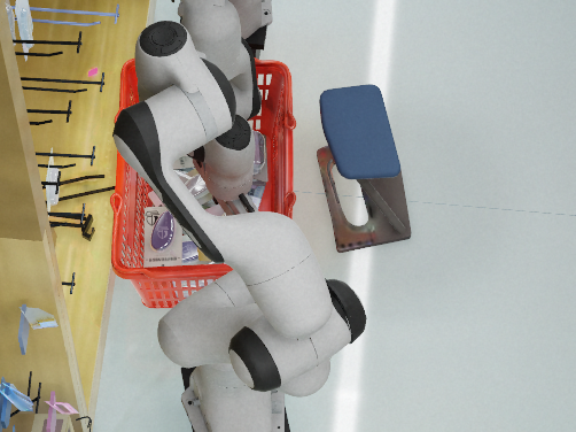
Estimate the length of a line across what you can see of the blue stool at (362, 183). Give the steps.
True size ≈ 31.1 cm
Edges: (343, 87), (375, 245)
Size in pixels = √((375 − 343)² + (245 − 87)²) = 161 px
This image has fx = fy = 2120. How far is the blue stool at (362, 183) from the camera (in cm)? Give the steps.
Distance from the camera = focal length × true size ÷ size in pixels = 2120 × 31.1 ÷ 161 = 409.5 cm
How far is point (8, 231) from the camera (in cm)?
310.3
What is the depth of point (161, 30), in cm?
302.2
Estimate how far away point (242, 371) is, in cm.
315.8
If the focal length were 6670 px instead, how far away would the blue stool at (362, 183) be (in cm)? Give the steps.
Distance from the camera = focal length × true size ÷ size in pixels = 6670 × 31.1 ÷ 161 = 1288.4 cm
